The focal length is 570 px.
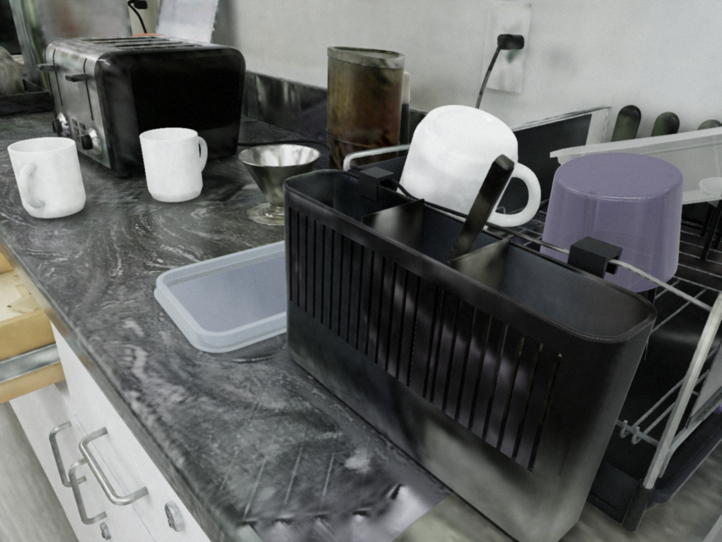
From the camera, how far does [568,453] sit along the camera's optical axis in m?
0.280

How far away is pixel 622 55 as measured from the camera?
26.83 inches

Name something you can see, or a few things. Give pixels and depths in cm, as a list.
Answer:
- dark utensil (481, 204): 27.8 cm
- plastic tub lid (230, 308): 55.5 cm
- cutlery caddy (374, 346): 37.2 cm

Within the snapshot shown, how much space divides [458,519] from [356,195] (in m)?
0.232

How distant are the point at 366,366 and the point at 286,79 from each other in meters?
0.937

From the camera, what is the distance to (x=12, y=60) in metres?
1.299

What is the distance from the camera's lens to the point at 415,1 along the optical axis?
889mm

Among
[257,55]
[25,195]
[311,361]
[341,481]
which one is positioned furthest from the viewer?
[257,55]

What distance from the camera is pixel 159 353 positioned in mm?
490

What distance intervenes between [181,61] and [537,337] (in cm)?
81.4

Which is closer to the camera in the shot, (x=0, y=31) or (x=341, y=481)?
(x=341, y=481)

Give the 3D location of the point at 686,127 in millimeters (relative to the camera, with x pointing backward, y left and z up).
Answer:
(-652, -374, 165)

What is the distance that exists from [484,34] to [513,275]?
598 millimetres

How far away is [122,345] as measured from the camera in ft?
1.636

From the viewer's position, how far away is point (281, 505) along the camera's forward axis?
352 mm

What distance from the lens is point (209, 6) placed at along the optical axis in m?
1.262

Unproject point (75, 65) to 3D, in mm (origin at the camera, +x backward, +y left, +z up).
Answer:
(-889, 448, 322)

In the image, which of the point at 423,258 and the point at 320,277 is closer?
the point at 423,258
